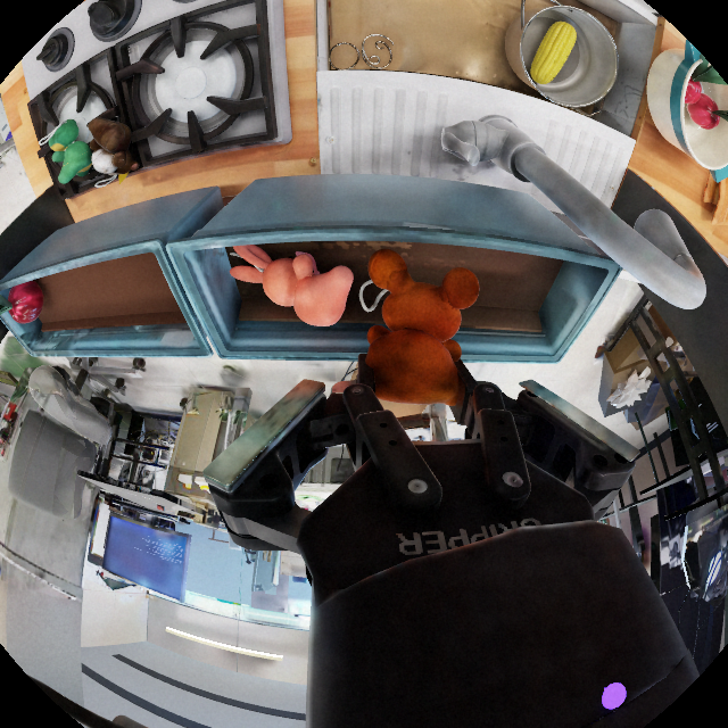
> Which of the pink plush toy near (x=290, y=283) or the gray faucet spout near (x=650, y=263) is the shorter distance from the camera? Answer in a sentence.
Measured from the camera, the closer of the pink plush toy near (x=290, y=283) and the gray faucet spout near (x=650, y=263) is the gray faucet spout.
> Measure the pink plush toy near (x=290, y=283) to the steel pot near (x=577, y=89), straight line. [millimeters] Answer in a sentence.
The direct distance between the pink plush toy near (x=290, y=283) and the steel pot near (x=577, y=89) works out to 401mm.
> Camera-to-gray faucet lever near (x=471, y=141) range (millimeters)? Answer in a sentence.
The distance from the camera to the gray faucet lever near (x=471, y=141) is 180mm.
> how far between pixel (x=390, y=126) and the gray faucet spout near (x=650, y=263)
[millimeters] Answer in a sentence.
A straight line from pixel (x=390, y=126) to the gray faucet spout near (x=650, y=263) would be 232mm long.
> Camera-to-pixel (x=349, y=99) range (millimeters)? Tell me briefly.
The z-distance from the camera to pixel (x=349, y=99) is 202mm.
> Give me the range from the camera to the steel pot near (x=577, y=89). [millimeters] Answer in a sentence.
Along the camera's viewing axis, the steel pot near (x=577, y=89) is 207mm out.
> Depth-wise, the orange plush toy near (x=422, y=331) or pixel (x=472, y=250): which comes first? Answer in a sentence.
Of the orange plush toy near (x=422, y=331) and pixel (x=472, y=250), the one in front from the camera's view is the orange plush toy near (x=422, y=331).
